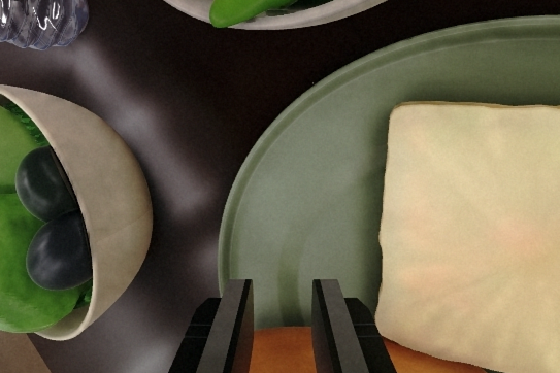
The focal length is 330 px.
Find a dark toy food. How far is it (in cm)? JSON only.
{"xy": [52, 181], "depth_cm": 15.3}
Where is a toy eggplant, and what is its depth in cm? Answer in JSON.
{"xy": [52, 252], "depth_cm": 16.3}
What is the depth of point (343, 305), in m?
0.080
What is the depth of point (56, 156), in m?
0.167
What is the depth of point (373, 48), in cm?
14.8
